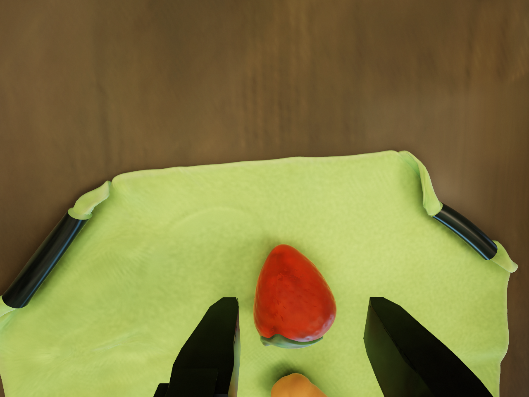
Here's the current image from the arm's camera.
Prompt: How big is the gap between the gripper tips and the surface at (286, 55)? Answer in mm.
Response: Around 126 millimeters to the surface at (286, 55).

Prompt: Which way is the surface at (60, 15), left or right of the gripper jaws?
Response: left

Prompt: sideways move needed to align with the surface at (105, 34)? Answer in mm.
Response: 87 millimeters to the left to line up with the surface at (105, 34).

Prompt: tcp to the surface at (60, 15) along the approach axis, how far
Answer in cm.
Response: 3.0 centimeters in the pointing direction.

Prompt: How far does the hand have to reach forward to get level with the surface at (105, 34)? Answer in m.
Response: About 0.032 meters along the axis.

